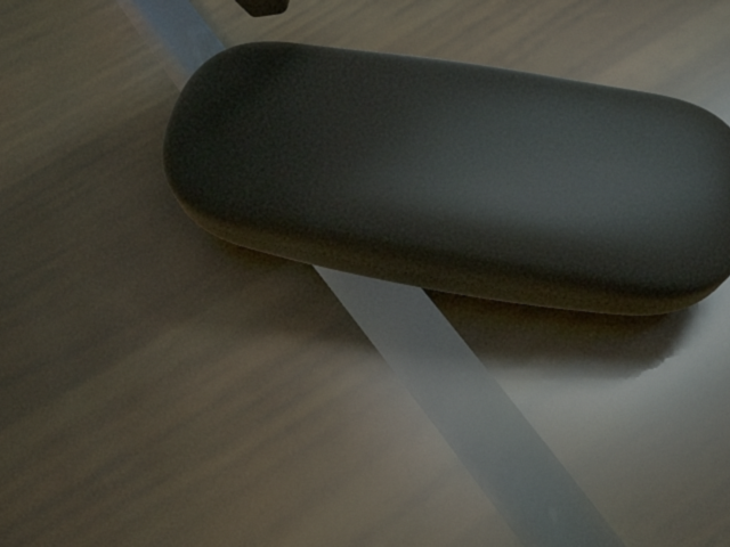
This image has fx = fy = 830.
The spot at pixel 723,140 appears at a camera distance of 223 millimetres.
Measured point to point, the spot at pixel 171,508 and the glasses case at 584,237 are 129 millimetres apart.
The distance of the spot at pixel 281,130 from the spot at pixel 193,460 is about 93 millimetres.
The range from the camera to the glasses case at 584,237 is 208 millimetres.
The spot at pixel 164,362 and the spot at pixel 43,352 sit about 37 millimetres from each other.
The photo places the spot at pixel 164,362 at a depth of 240 millimetres.
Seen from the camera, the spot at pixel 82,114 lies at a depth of 278 millimetres.
